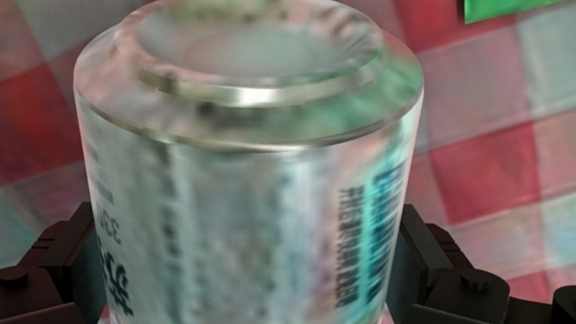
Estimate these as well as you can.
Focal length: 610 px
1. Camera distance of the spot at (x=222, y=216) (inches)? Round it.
4 in
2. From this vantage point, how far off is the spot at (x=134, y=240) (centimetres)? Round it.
11 cm
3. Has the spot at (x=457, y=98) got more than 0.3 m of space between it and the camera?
nope
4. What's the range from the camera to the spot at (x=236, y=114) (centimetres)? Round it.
9 cm
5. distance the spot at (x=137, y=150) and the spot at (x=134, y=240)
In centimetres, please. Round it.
2 cm
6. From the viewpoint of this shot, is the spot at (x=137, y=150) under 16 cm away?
yep
